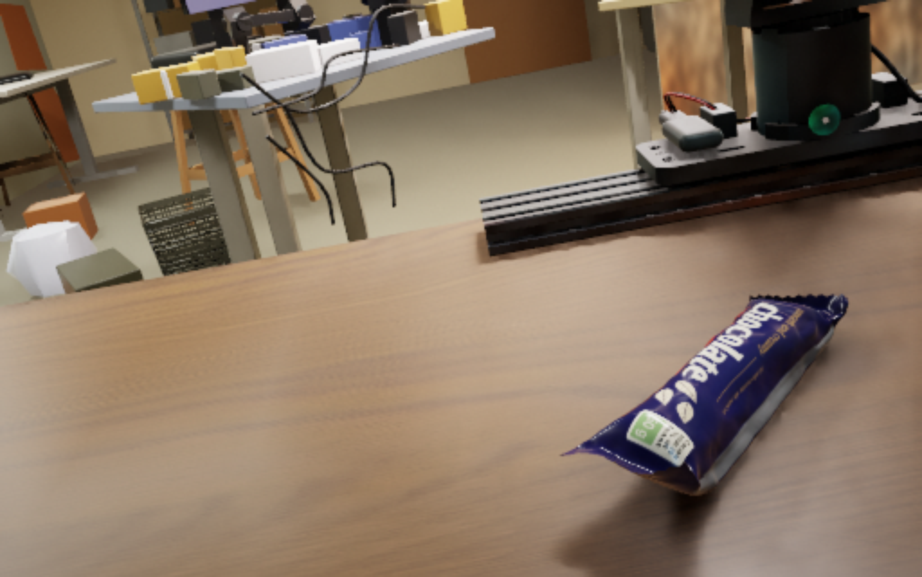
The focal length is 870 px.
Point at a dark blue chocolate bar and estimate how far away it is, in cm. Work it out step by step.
Position in the image: (665, 440)
Edges: (689, 359), (755, 438)
Span in pixels = sqrt((755 - 689)^2 + (438 - 359)^2) = 103 px
True span: about 3.2 cm
Distance = focal length * true span / span in pixels = 870 * 3.2 / 103 = 27.0 cm
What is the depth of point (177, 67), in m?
1.82
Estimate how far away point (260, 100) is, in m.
1.65
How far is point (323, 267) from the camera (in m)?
0.54
